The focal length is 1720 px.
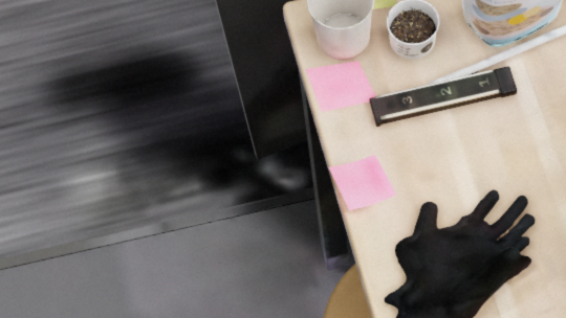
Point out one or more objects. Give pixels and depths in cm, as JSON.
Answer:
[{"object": "white stick", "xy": [506, 52], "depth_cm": 262.8}, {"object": "black bar", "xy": [478, 82], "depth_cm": 260.6}, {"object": "white container", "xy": [401, 50], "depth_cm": 262.9}, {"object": "pink sticky note", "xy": [348, 87], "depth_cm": 263.3}, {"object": "black glove", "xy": [433, 312], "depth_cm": 244.8}]

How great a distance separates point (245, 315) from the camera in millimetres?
3578

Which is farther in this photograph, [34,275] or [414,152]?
[34,275]

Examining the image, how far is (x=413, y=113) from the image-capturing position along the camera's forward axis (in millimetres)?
2593

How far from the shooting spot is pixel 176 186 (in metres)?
3.721

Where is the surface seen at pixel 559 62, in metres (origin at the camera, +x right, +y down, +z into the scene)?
(0.423, -0.148, 2.628)

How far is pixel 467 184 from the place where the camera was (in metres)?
2.552

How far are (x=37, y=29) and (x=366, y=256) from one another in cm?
162.6

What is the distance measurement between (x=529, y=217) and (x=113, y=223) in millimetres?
1392

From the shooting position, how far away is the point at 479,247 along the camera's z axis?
97.74 inches

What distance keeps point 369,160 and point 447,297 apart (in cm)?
25.6

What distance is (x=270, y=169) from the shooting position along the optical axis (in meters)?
3.721

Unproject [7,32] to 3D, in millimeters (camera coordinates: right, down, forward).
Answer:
(-628, -288, 3925)

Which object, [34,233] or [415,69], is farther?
[34,233]

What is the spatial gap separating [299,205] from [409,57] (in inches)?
42.55

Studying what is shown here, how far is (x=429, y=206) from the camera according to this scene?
8.277 feet

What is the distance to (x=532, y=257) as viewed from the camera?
8.187ft

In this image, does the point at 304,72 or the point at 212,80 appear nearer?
the point at 304,72
